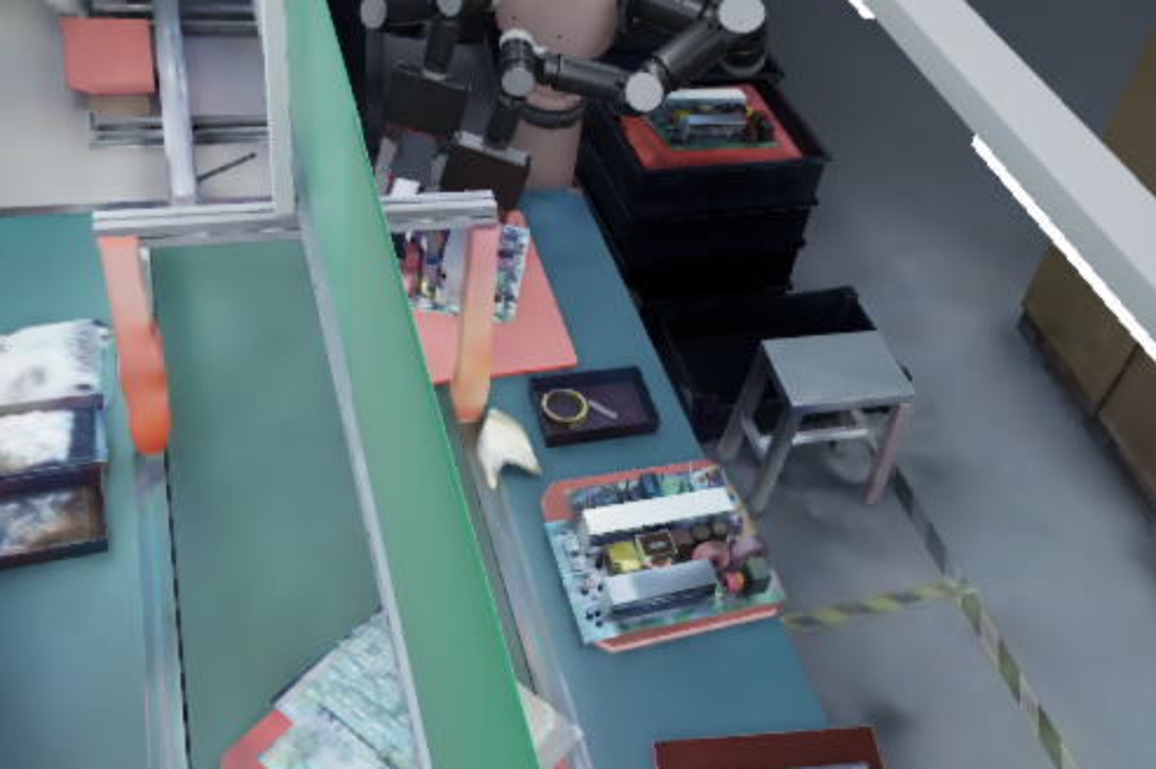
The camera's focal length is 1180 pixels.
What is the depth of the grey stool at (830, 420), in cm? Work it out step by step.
Actual size: about 47.1 cm
Edge pixels: (727, 428), (909, 414)
Size in the image = sqrt((909 - 727)^2 + (428 - 414)^2) = 183 px
Depth = focal length * actual size / size in the image = 1180 * 47.1 / 183 = 303.7 cm
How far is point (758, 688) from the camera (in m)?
1.810
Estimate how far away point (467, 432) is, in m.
2.057
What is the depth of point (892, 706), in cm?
265.7
